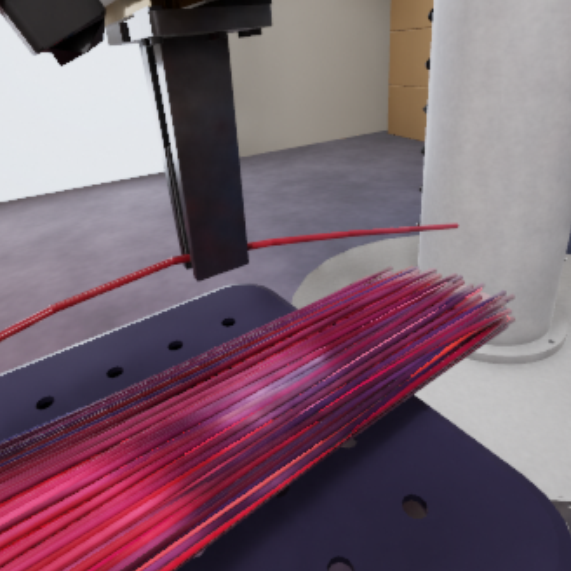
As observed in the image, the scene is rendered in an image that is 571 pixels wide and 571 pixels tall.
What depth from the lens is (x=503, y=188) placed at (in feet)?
1.398

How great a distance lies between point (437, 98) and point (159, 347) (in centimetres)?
37.1

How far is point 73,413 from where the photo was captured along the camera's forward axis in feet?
0.654

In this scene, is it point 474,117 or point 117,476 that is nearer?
point 117,476

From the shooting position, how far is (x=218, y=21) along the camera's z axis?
0.108 metres

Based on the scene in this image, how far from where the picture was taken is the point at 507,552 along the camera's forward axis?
0.186 metres

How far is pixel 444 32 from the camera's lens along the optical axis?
1.296ft

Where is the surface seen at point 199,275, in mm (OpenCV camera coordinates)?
(-36, -6, 167)

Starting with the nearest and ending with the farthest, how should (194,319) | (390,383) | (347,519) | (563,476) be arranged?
(347,519), (390,383), (194,319), (563,476)

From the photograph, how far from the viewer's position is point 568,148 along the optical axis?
40.6cm

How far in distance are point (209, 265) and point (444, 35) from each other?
1.251ft

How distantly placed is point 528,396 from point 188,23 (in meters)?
0.493

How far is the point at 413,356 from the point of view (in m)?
0.234

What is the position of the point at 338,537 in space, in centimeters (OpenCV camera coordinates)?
(1.9, 9.8, 19.2)

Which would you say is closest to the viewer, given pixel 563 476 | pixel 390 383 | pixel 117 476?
pixel 117 476

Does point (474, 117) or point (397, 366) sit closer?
point (397, 366)

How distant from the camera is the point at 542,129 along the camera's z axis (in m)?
0.391

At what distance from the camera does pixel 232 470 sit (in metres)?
0.180

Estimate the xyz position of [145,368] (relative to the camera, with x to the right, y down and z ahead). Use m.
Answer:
(-0.094, 0.050, 0.282)

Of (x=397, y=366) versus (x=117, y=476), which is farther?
(x=397, y=366)

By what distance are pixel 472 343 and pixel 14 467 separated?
0.230 metres

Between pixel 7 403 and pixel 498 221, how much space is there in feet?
1.475

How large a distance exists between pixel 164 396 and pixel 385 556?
0.110 meters
